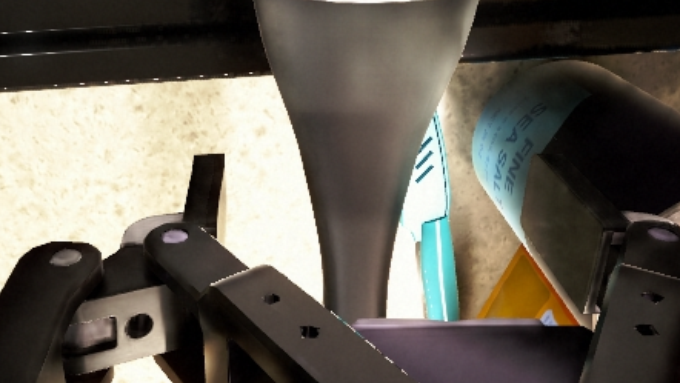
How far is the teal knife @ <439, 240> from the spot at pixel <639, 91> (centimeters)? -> 11.9 centimetres
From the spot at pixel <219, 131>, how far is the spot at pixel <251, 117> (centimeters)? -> 1.8 centimetres
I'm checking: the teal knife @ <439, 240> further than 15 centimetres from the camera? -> yes
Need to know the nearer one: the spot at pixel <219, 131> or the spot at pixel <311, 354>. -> the spot at pixel <311, 354>
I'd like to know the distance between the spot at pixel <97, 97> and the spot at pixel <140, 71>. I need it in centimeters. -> 7.1 centimetres
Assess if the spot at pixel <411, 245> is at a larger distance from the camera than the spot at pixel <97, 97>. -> yes
